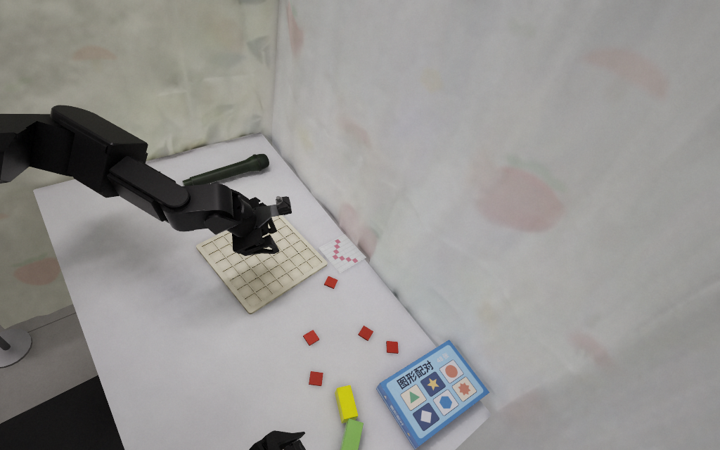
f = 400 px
Could you estimate how far the white pattern card at pixel 344,249 is from the camera? [centimeters] Number only.
Answer:
102.2
Estimate depth: the green block at pixel 349,441. [centimeters] Number only.
Answer:
71.0
I want the one farther from the camera, pixel 695,68 or the blue game box at pixel 432,375.
Answer:
blue game box at pixel 432,375
What's the camera depth reading for the yellow block at pixel 349,408? [centimeters] Number only.
Answer:
74.8
Tell me the distance between the camera and pixel 678,425. [centimeters] Number only.
Answer:
49.6
i need the depth for pixel 323,207
[centimeters] Number only.
Answer:
113.6
Which lies at a shorter distance from the camera: pixel 543,68 or pixel 22,248?
Answer:
pixel 543,68
Distance between the white pattern card at pixel 344,249 and the yellow block at pixel 349,408 please
[centimeters] Number only.
Answer:
39.3
